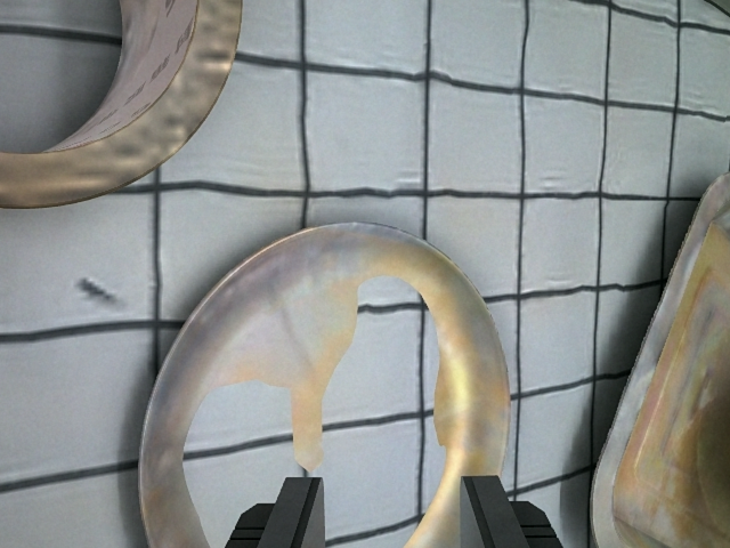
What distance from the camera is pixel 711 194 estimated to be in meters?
0.347

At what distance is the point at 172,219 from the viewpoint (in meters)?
0.227

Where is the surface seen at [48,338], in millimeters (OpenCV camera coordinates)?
(-83, 17, 210)

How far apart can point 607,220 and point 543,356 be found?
66mm

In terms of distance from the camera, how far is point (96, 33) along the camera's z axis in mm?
211

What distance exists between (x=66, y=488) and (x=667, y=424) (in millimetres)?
265

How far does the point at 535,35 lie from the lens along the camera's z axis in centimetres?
30.1

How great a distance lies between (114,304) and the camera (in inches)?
8.61

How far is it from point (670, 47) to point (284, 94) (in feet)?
0.638

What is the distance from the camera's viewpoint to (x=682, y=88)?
35.5cm

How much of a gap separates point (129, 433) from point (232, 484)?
0.121 feet

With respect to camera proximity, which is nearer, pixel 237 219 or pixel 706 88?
pixel 237 219

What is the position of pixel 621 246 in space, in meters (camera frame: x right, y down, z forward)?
(0.110, -0.012, 0.343)

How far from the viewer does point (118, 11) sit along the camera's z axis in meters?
0.214

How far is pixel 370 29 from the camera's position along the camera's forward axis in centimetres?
25.8

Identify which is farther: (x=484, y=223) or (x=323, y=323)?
(x=484, y=223)

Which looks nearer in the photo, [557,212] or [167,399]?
[167,399]

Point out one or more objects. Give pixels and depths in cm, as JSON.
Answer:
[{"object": "tape roll", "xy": [197, 41], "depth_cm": 17.4}, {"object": "round dish", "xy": [290, 341], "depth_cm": 25.0}]
